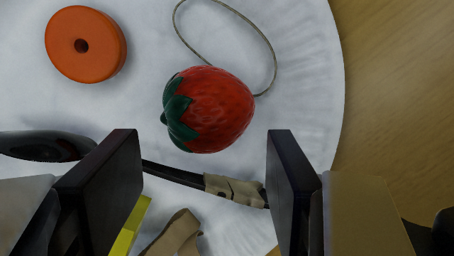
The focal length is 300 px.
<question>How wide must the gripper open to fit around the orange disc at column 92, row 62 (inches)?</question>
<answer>1.5 inches wide.</answer>
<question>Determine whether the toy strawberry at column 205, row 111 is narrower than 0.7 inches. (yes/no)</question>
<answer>No.</answer>
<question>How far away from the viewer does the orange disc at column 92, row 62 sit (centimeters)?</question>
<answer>Its depth is about 14.5 centimeters.</answer>
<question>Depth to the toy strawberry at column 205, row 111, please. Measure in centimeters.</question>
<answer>Somewhere near 12.2 centimeters.</answer>
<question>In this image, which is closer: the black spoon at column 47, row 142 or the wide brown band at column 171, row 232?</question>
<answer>That would be the black spoon.</answer>
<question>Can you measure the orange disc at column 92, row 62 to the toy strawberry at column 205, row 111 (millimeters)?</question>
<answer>Somewhere around 66 millimeters.</answer>
